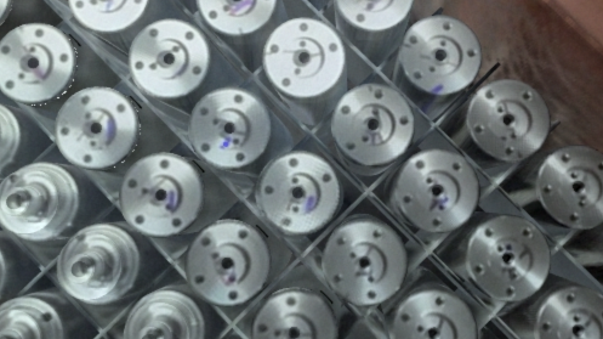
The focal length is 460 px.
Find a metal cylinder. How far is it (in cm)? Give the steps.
Pixel: (382, 131)
Endpoints: (341, 97), (400, 156)
Size in the image = √((400 − 341)² + (156 − 97)²) = 83 px
Real size ≈ 3.9 cm
Depth = focal length × real size / size in the image = 460 × 3.9 / 83 = 21.6 cm
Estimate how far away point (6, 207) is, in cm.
21.0
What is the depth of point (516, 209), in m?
0.237
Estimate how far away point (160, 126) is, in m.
0.239
